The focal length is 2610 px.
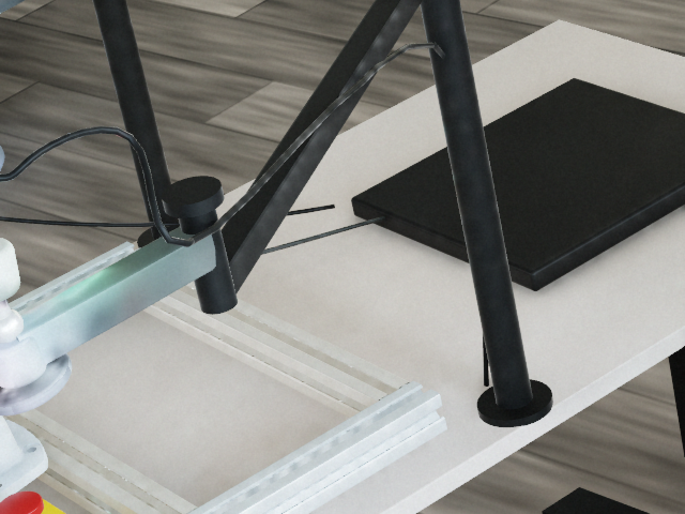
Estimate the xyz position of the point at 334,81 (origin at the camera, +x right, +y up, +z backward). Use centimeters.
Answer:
(-0.6, 12.4, -184.7)

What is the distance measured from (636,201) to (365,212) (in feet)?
0.926

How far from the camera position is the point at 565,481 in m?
3.419

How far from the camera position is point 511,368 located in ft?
7.291

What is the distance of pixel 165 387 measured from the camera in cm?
240.7

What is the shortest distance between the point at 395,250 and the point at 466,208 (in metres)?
0.404

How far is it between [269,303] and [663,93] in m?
0.516

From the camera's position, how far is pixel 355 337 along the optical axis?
2.417 metres

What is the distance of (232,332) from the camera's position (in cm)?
240.5

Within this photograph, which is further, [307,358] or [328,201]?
[328,201]

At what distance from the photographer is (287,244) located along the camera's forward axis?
99.82 inches

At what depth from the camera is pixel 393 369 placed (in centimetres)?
235.3

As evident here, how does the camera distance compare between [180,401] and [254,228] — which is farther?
[180,401]

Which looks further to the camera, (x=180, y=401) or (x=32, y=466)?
(x=180, y=401)

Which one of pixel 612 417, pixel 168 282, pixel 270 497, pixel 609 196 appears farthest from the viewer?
pixel 612 417

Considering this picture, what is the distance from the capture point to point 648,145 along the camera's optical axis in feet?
8.505

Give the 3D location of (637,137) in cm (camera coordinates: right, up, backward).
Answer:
(29.5, 12.0, -261.1)

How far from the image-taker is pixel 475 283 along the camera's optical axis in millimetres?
2191

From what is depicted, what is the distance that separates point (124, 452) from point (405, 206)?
16.88 inches

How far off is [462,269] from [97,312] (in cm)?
95.4

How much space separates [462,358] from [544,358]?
0.076 m

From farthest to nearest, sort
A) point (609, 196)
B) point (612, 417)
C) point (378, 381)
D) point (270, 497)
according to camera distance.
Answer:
point (612, 417) → point (609, 196) → point (378, 381) → point (270, 497)

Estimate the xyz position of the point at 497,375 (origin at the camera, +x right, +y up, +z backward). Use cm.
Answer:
(13.2, -10.1, -222.9)
